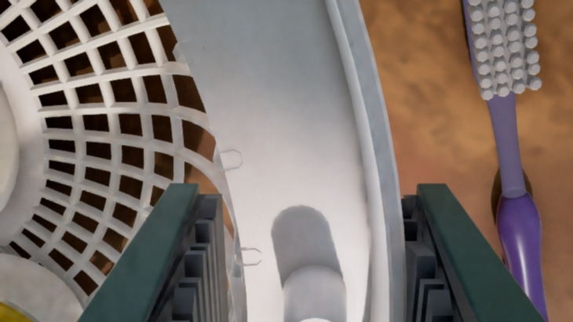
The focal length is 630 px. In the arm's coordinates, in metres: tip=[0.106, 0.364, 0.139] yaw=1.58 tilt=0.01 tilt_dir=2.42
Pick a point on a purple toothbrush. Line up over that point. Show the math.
Purple toothbrush: at (511, 68)
Where the gripper would land: (303, 116)
Error right in the picture ≈ 0.048 m
Error up in the picture ≈ 0.016 m
Picture right, in the arm's axes = (cos(yaw), sin(yaw)) = (cos(1.58), sin(1.58)) = (-0.009, 1.000)
Picture up, in the arm's axes = (-sin(yaw), cos(yaw)) = (-1.000, -0.009)
Move = error right * picture right + error up * picture up = 0.048 * (-0.009, 1.000) + 0.016 * (-1.000, -0.009) = (-0.016, 0.048) m
New position = tip + move = (0.106, 0.364) + (-0.016, 0.048) = (0.090, 0.412) m
Length of the move = sqrt((-0.016)^2 + 0.048^2) = 0.051 m
Lined up to begin with (within 0.02 m)? 0.051 >= 0.02, so no
